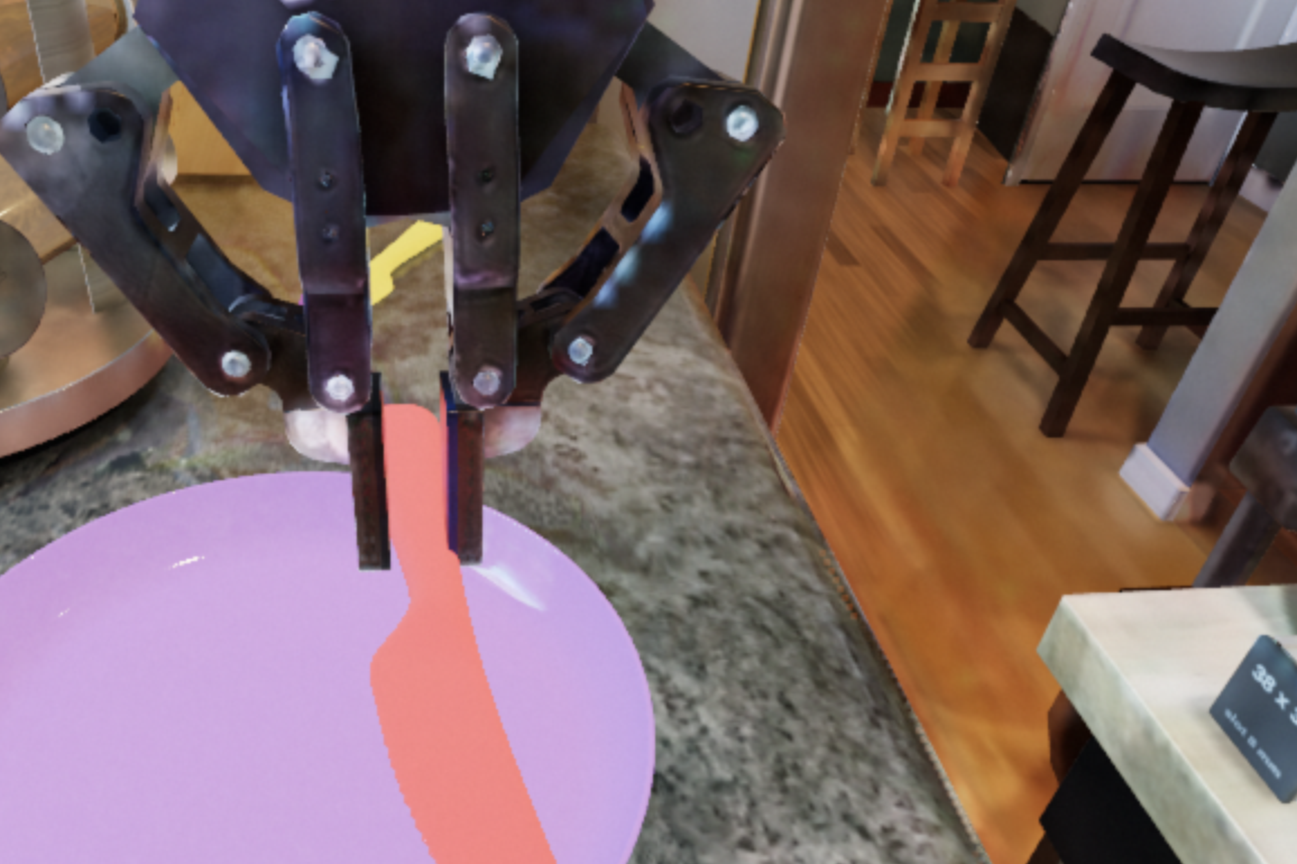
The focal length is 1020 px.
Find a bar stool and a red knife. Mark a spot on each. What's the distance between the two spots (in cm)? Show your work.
Bar stool: pixel (1170, 70), depth ≈ 169.1 cm
Red knife: pixel (494, 858), depth ≈ 14.9 cm
Gap in the image plane ≈ 134.3 cm
Depth gap = 169.1 − 14.9 = 154.2 cm
Total distance = √(gap in the image plane² + depth gap²) = √(134.3² + 154.2²) = 204.5 cm
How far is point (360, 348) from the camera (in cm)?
18.7
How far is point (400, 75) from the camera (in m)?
0.167
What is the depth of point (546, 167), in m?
0.181
